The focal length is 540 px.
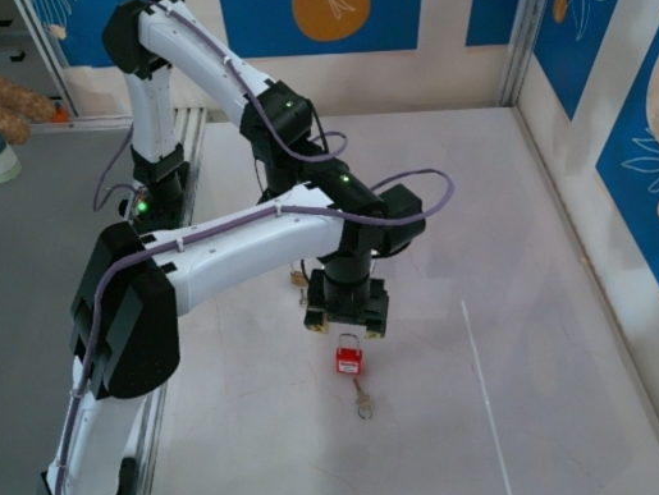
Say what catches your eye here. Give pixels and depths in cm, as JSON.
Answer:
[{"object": "jar", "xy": [1, 159], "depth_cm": 110.9}, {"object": "red padlock", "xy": [348, 361], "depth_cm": 80.9}]

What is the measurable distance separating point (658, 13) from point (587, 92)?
0.215 m

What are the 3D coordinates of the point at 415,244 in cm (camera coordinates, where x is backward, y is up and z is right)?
(-100.4, 0.5, 16.1)

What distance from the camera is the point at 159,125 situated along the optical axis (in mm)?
875

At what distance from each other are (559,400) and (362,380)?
0.296 metres

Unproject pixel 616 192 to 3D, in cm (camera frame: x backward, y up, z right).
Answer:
(-87.1, 9.0, 47.0)

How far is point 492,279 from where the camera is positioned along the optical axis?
94.7 cm

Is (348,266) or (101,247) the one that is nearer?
(101,247)

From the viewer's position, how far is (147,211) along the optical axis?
1.049 meters

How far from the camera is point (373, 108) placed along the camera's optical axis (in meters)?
1.313

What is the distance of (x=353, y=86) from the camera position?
1.264 metres

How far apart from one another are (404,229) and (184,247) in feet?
0.899

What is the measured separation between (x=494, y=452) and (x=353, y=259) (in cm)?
38.0

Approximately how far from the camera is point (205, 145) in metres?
1.214

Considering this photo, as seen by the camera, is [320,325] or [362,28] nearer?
[320,325]

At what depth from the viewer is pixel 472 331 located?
2.888ft

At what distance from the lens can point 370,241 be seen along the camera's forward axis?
0.564 m
